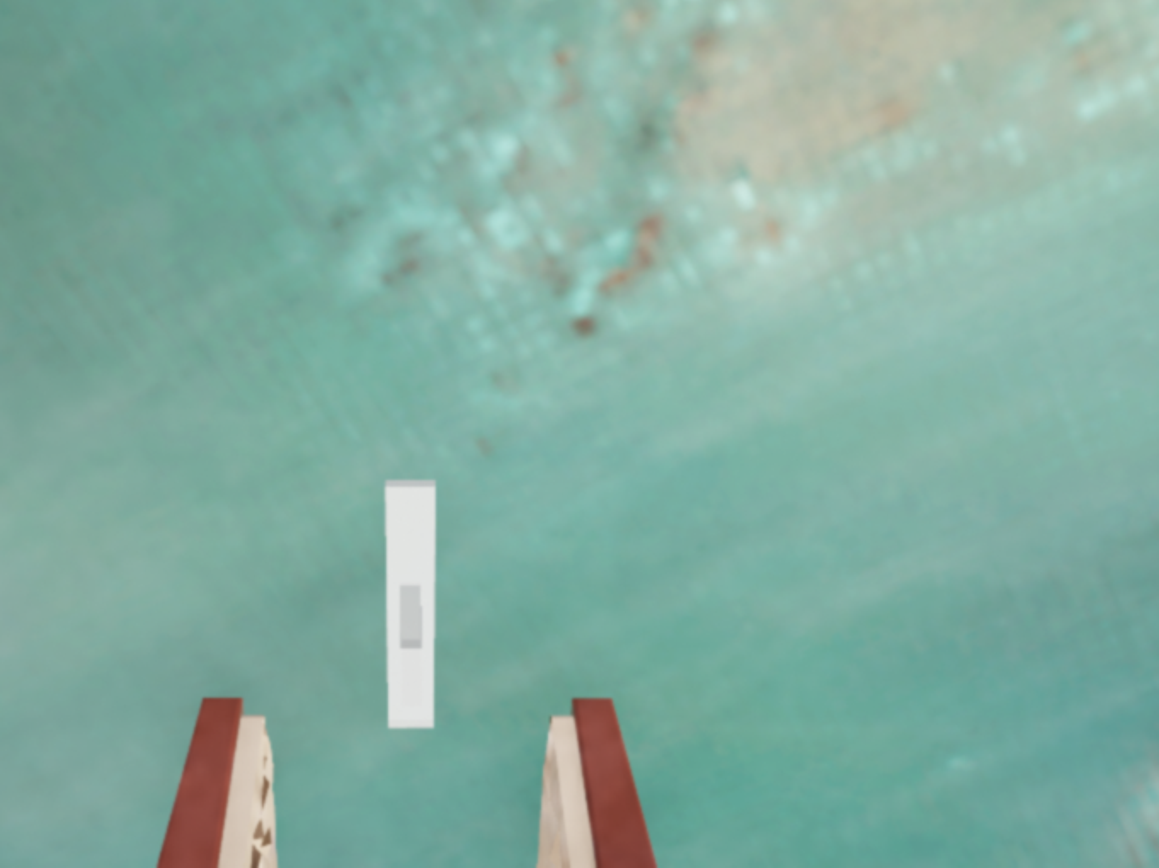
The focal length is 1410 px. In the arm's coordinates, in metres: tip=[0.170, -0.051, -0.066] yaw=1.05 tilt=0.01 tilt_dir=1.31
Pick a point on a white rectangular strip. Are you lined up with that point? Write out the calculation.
White rectangular strip: pixel (414, 582)
Spot straight below the gripper: (406, 665)
Gap right in the picture ≈ 0.001 m
Gap up in the picture ≈ 0.002 m
Picture right, in the arm's axes = (cos(yaw), sin(yaw)) = (cos(1.05), sin(1.05)) = (0.498, 0.867)
Picture up, in the arm's axes = (-sin(yaw), cos(yaw)) = (-0.867, 0.498)
Move = gap right · picture right + gap up · picture up = 0.001 · (0.498, 0.867) + 0.002 · (-0.867, 0.498) = (-0.001, 0.002) m
Goal = tip + move = (0.170, -0.051) + (-0.001, 0.002) = (0.169, -0.049) m
Distance to move = √((-0.001)² + 0.002²) = 0.002 m
Lined up (within 0.02 m)? 0.002 < 0.02, so yes
